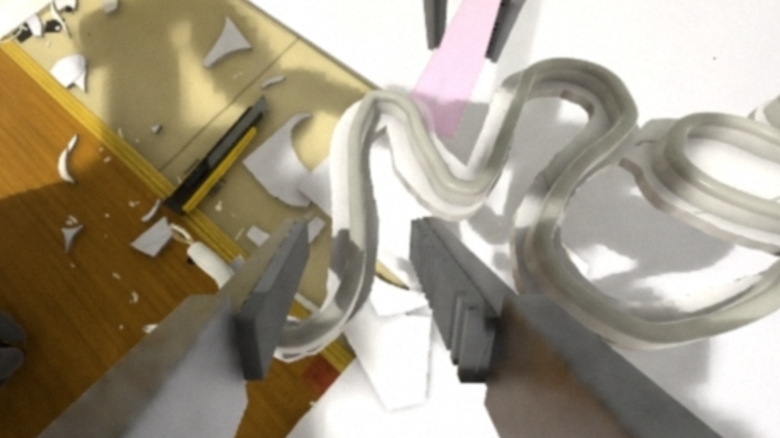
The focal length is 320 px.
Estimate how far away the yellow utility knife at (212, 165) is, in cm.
36.9
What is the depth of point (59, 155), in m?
0.411
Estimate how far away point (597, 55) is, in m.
0.350
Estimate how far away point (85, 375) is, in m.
0.326
